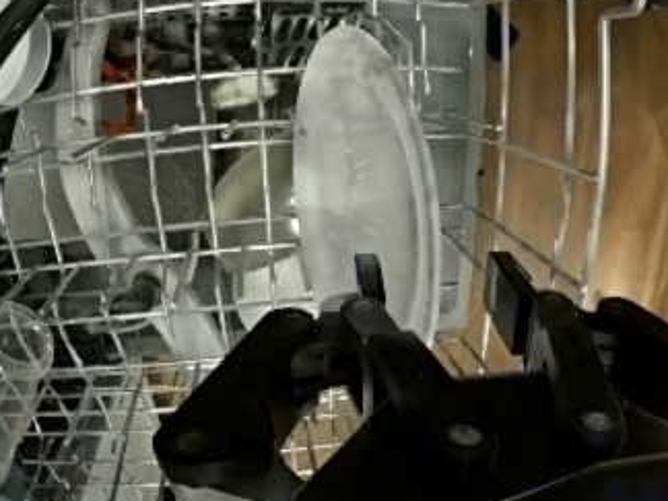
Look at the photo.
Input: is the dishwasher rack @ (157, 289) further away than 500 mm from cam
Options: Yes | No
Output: No
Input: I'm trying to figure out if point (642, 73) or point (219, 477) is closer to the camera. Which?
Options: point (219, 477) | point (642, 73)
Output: point (219, 477)
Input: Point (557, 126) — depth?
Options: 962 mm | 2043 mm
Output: 962 mm
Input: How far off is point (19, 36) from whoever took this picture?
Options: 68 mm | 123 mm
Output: 68 mm
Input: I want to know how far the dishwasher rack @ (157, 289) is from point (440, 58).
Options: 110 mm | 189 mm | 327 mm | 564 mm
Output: 564 mm
